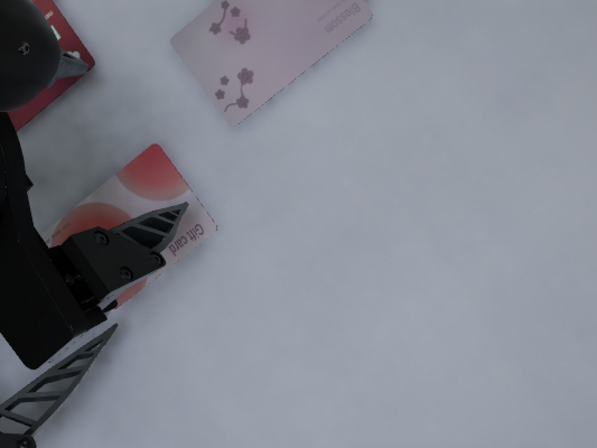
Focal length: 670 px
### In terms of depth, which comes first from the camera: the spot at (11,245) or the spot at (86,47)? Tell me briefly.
The spot at (11,245), I think.

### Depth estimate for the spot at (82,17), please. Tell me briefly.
It's roughly 13.3 inches from the lens.

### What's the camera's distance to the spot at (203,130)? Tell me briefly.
I'd say 13.0 inches.

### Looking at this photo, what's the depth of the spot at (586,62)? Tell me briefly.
It's roughly 11.5 inches from the lens.

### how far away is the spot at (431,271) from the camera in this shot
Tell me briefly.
Roughly 12.2 inches from the viewpoint.

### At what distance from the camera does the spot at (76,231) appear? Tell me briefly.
The camera is 13.5 inches from the spot at (76,231).

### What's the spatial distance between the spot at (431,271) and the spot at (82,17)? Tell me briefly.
Somewhere around 8.4 inches.

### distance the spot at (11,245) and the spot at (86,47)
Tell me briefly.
Just about 6.5 inches.

